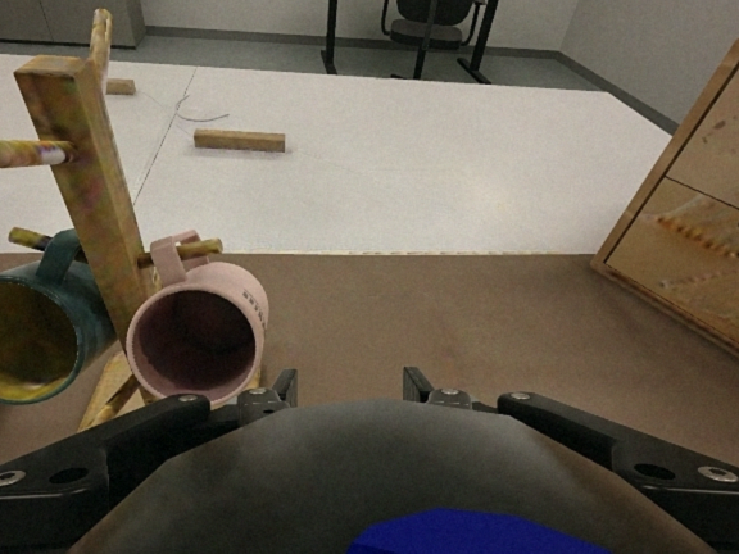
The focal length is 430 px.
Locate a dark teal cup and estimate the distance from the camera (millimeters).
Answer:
[33, 346], 293 millimeters

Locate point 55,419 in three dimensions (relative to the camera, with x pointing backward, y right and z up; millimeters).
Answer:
(-396, -308, -140)

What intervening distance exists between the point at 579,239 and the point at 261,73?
92.1 centimetres

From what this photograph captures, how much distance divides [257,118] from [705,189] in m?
0.81

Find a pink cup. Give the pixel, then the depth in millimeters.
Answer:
[172,357], 297 millimeters

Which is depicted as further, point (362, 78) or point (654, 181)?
point (362, 78)

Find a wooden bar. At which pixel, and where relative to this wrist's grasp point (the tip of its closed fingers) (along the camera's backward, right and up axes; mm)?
[214,137], offset (-638, -295, 317)

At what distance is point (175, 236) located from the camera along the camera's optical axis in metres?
0.26

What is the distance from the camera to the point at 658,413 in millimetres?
509

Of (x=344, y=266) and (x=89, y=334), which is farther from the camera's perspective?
(x=344, y=266)

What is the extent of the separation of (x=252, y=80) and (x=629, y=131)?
3.286 feet

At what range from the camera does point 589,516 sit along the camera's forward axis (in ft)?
0.08

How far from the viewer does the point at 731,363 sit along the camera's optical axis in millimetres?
584

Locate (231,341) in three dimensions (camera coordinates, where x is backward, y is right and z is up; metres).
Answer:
(-0.344, -0.115, -0.053)

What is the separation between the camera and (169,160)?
77.2cm

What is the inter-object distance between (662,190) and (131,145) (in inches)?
34.66

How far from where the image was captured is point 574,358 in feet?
1.81

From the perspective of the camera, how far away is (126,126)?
84.8cm

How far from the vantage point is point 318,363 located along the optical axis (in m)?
0.49

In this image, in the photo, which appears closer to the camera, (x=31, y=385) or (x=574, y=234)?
(x=31, y=385)
